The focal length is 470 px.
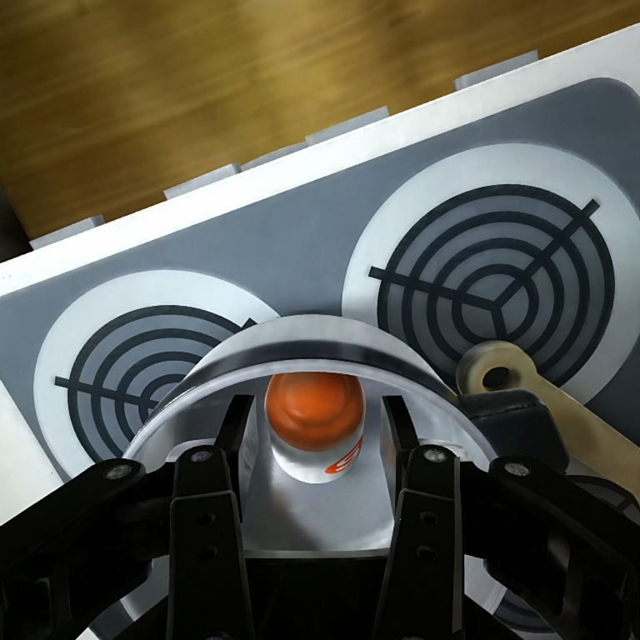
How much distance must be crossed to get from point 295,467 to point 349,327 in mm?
50

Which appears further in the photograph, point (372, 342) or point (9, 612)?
point (372, 342)

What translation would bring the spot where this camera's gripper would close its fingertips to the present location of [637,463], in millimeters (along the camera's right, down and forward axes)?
(130, 25, 32)

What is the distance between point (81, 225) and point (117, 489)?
0.530ft

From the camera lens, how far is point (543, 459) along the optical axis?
135 mm

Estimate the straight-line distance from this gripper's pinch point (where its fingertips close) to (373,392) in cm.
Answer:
3.6

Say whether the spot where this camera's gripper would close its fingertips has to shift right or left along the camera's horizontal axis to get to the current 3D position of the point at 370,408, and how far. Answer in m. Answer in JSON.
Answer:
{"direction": "right", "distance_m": 0.021}

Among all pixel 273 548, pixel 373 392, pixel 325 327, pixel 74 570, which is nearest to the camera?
pixel 74 570

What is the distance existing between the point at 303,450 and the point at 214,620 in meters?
0.072

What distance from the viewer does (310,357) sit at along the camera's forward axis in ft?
0.409

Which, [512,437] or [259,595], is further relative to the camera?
[512,437]

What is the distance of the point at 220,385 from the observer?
12.4 centimetres

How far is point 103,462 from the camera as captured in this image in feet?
0.360

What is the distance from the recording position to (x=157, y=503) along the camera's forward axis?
10.5 cm

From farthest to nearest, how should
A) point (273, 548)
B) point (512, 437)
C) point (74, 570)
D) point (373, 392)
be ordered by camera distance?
point (273, 548)
point (373, 392)
point (512, 437)
point (74, 570)

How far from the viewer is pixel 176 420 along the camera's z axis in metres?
0.184

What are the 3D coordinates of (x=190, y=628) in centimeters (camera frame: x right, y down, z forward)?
(-1.7, 4.0, 6.2)

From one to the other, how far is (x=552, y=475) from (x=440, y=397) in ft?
0.109

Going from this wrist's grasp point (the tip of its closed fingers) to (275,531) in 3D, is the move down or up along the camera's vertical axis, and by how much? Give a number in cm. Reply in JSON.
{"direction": "down", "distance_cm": 5.9}

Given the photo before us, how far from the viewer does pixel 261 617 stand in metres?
0.068

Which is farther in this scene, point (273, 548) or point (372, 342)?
point (273, 548)

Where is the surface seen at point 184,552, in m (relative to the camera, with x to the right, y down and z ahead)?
(-0.022, 0.037, 0.076)

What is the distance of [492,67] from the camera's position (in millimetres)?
204

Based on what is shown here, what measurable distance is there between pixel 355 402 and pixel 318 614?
2.54 inches

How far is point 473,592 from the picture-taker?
156 millimetres

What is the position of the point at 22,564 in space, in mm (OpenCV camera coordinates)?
(-51, 42, 81)
